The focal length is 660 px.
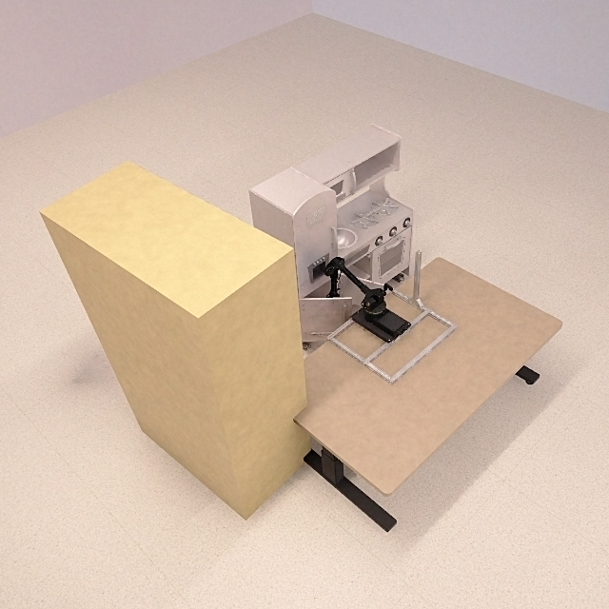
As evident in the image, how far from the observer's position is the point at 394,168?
3296 mm

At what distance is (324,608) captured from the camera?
244.6 cm

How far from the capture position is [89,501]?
111.13 inches

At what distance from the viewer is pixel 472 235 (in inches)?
157.02

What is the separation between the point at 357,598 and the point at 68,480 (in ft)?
4.44

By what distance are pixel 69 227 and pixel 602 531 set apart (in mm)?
2316

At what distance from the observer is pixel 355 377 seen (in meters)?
2.77

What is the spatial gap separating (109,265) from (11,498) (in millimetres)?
1341

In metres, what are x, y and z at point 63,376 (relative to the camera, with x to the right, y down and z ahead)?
(-1.223, 0.364, 3.351)

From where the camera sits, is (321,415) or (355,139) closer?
(321,415)

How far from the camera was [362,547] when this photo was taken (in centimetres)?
260.8

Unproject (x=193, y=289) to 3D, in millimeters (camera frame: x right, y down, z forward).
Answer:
(-336, -45, 2001)

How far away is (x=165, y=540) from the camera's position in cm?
267.5

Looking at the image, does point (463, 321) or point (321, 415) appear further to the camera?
point (463, 321)

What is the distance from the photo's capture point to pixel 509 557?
2.55 m

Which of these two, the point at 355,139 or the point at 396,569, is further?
the point at 355,139

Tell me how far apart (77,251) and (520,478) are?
78.59 inches
